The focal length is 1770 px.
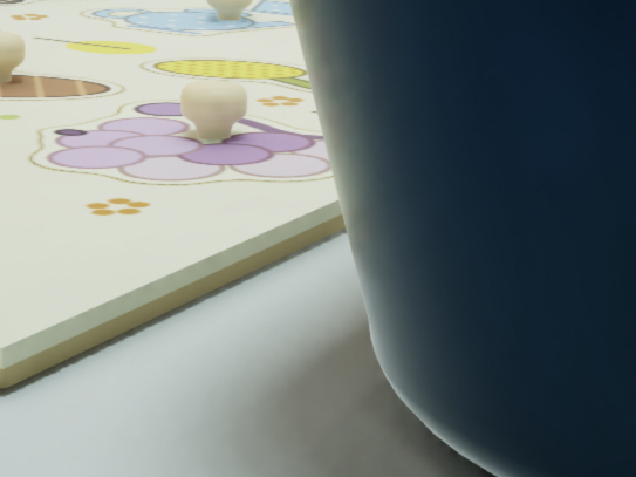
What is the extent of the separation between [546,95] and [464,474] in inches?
2.11

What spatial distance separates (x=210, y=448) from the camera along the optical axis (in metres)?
0.187

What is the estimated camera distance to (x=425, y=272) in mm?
163

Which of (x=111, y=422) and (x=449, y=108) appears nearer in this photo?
(x=449, y=108)

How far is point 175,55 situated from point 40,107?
6.4 centimetres

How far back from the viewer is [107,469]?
0.595ft

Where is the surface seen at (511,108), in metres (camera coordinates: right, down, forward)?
(0.016, -0.011, 0.144)

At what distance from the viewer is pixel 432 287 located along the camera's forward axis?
6.41 inches

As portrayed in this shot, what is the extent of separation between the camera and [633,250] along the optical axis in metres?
0.143

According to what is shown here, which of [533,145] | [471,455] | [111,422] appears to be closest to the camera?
[533,145]

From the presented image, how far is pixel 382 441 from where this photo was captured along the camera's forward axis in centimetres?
19.0

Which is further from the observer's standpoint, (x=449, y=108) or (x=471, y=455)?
(x=471, y=455)

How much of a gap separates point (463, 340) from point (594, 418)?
0.015 metres

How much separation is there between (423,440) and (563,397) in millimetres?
38

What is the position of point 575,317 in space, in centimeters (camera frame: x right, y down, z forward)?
(2.2, 0.7, 15.0)

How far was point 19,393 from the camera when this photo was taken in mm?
202

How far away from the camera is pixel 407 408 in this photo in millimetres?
199

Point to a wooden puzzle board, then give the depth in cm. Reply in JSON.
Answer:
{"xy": [134, 242], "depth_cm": 24.2}
